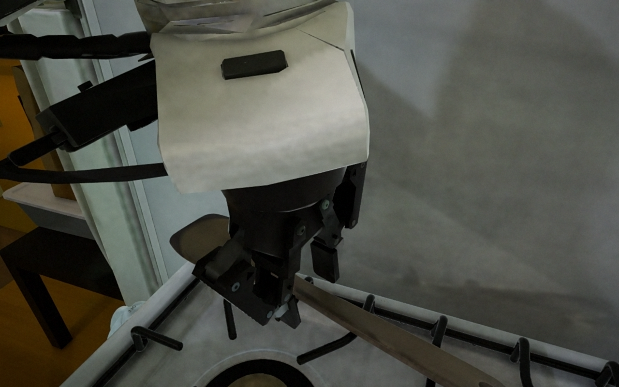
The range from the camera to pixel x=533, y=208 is 32.2 cm.
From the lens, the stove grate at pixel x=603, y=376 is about 28.0 cm away.
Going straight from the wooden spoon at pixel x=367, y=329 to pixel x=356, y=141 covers 20.7 cm.
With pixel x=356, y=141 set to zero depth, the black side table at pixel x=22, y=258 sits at 105.8 cm.
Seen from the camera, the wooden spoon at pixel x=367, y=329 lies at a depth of 28.5 cm.
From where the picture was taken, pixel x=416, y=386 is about 31.2 cm away.
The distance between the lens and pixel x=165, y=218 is 51.0 cm.
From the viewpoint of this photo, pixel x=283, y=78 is 12.1 cm away.
